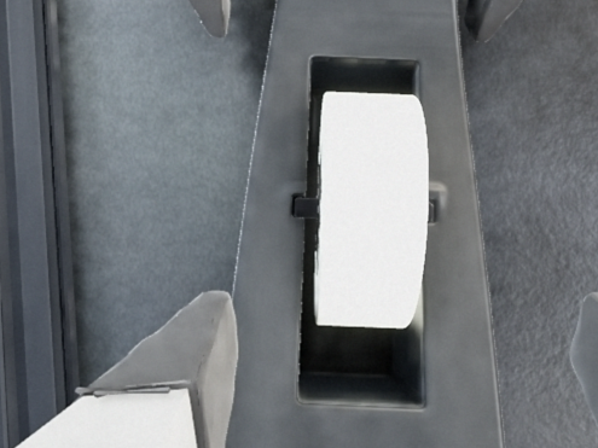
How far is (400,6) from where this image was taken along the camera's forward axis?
0.165m

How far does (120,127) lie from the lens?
200 millimetres

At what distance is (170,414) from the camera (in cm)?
7.4

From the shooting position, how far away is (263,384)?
13.9 centimetres

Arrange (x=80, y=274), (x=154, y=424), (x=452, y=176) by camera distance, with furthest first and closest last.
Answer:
(x=80, y=274), (x=452, y=176), (x=154, y=424)

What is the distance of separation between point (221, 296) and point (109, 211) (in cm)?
10.7

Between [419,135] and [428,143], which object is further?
[428,143]

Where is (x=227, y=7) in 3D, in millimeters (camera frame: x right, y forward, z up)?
(-17, 172, 53)

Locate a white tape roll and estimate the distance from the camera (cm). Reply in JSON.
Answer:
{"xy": [377, 274], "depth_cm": 13.3}

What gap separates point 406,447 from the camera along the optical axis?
5.32 inches

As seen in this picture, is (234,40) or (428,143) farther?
(234,40)

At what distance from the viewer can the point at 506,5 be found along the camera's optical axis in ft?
0.544

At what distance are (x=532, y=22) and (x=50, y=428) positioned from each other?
0.179 m

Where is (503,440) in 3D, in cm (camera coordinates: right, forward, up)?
(3.9, 13.6, -4.2)

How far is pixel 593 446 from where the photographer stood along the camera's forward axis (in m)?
0.194

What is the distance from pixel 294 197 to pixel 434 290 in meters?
0.036

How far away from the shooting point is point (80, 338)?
196 mm
